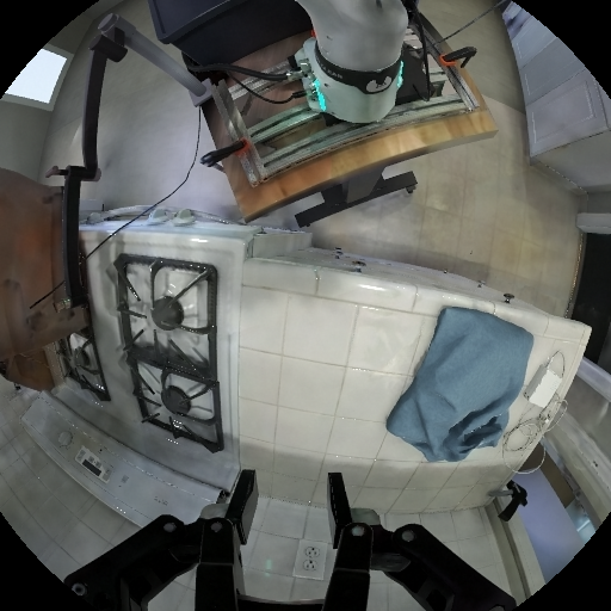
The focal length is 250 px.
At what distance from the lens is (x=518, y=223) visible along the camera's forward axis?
41.20 inches

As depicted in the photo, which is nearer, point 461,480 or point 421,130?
point 421,130

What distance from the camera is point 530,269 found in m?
1.094

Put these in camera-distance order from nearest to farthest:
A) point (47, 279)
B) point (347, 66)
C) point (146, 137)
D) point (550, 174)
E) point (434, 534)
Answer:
1. point (347, 66)
2. point (47, 279)
3. point (434, 534)
4. point (550, 174)
5. point (146, 137)

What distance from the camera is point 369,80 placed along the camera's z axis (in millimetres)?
233

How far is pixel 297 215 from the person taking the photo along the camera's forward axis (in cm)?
115.4

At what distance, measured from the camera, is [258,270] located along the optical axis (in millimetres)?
397

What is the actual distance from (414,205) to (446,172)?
0.279 m

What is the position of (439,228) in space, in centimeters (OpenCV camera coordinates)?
(69.5, -39.9, 114.7)

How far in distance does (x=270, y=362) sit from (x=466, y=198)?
1.301 m

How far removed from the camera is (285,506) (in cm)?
54.0

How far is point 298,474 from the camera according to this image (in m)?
0.512

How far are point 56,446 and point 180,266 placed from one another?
2.182 feet

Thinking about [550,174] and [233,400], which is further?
[550,174]

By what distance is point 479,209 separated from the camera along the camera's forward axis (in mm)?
1079

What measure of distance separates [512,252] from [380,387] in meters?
1.333

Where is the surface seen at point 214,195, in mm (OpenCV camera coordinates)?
(-514, -621, 1274)
